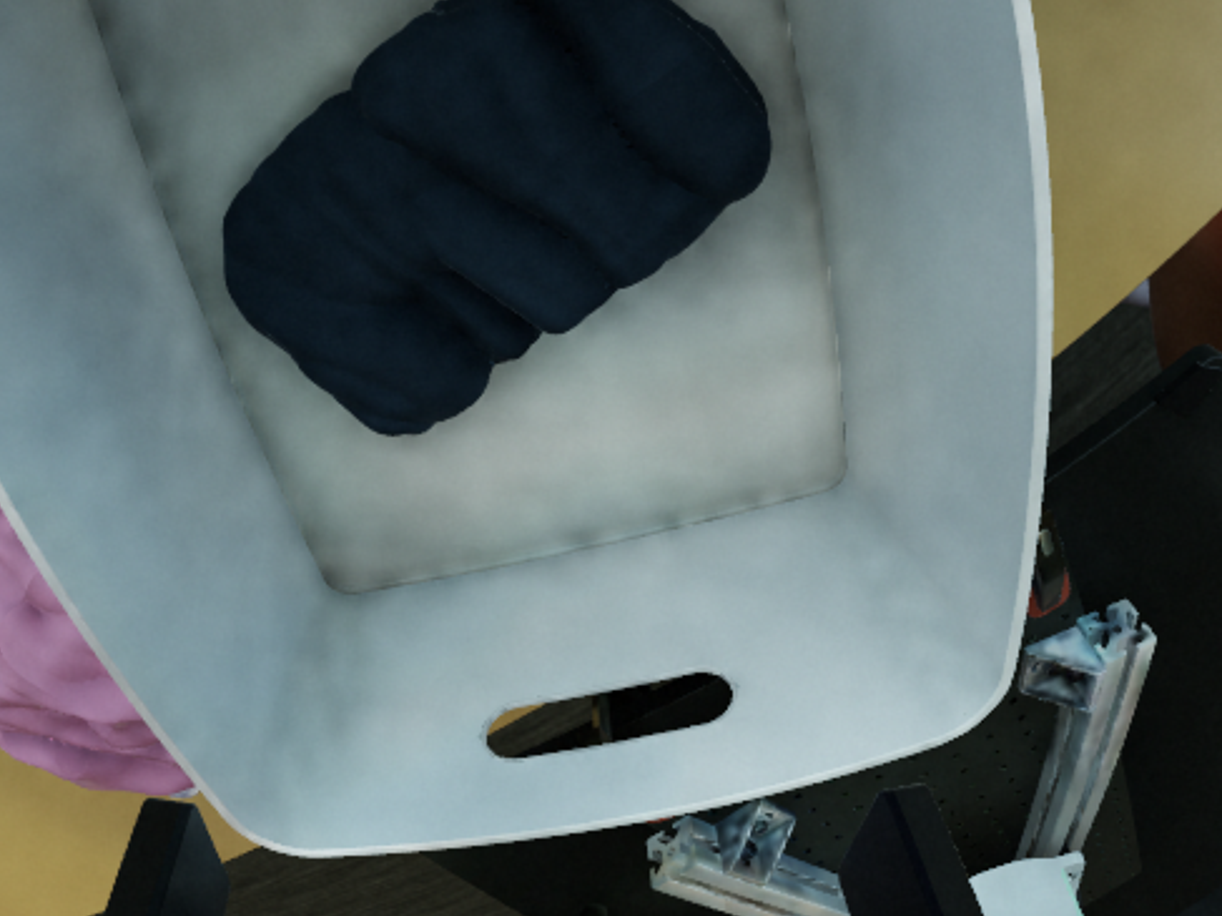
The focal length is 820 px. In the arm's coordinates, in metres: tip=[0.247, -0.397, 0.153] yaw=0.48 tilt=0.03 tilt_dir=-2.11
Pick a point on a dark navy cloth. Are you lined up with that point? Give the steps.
Dark navy cloth: at (427, 269)
Where the gripper would land: (526, 290)
Gap right in the image ≈ -0.037 m
Gap up in the image ≈ 0.003 m
Image right, in the arm's axes = (cos(yaw), sin(yaw)) = (cos(0.48), sin(0.48)) = (0.887, 0.462)
Image up, in the arm's axes = (-sin(yaw), cos(yaw)) = (-0.462, 0.887)
Move = gap right × image right + gap up × image up = -0.037 × (0.887, 0.462) + 0.003 × (-0.462, 0.887) = (-0.034, -0.014) m
Goal = tip + move = (0.247, -0.397) + (-0.034, -0.014) = (0.213, -0.411) m
Distance to move = √((-0.034)² + (-0.014)²) = 0.037 m
Lined up (within 0.02 m)? 0.037 ≥ 0.02, so no
